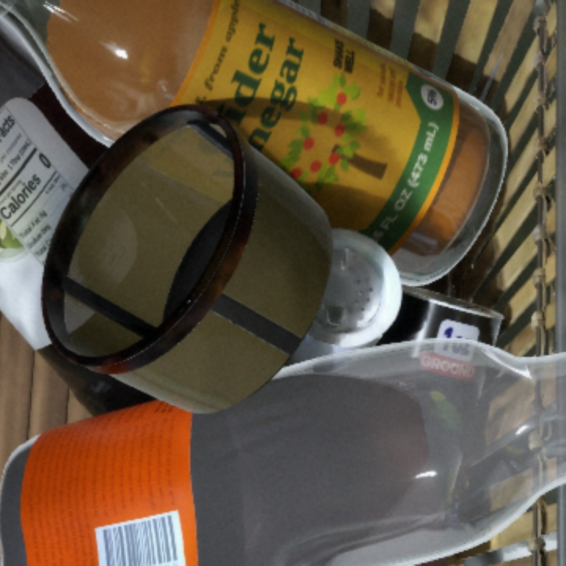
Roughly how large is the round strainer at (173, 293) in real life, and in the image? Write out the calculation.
Physical size ≈ 8.4 cm
Endpoints: (128, 385), (249, 143)
Size in the image = √((249 − 128)² + (385 − 143)²) = 271 px
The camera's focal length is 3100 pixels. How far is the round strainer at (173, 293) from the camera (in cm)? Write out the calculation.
Distance from the camera = focal length × physical size / size in the image = 3100 × 8.4 / 271 = 96.1 cm
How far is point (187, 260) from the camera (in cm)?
102.4
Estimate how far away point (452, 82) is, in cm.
107.7
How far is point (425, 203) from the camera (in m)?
1.025
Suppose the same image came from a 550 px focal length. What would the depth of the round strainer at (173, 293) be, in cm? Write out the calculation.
Distance from the camera = focal length × physical size / size in the image = 550 × 8.4 / 271 = 17.0 cm
